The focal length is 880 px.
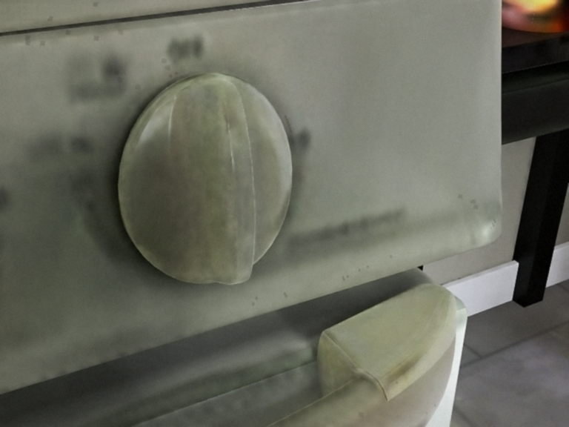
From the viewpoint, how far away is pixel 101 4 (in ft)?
0.716

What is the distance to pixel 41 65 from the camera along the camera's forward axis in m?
0.215

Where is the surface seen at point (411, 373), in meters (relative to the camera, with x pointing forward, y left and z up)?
(0.270, -0.039, -0.049)

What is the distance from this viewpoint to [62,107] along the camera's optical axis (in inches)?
8.67

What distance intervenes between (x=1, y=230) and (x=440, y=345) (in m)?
0.143

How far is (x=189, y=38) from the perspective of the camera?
0.233 metres

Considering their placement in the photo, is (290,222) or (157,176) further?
(290,222)

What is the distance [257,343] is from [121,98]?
0.102m

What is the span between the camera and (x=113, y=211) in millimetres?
233

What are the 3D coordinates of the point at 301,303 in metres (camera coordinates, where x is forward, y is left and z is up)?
(0.312, -0.006, -0.032)

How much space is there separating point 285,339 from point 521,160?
1.366 meters

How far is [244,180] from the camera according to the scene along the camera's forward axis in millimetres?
218

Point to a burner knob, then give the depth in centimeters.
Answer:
[185, 184], 23.0 centimeters

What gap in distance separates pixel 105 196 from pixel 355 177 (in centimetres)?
8.0

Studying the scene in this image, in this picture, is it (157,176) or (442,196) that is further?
(442,196)

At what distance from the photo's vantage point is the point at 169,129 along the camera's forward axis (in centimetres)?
22.6

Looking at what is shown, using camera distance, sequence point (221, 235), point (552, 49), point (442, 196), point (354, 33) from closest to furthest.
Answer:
point (221, 235), point (354, 33), point (442, 196), point (552, 49)

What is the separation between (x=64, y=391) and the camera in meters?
0.267
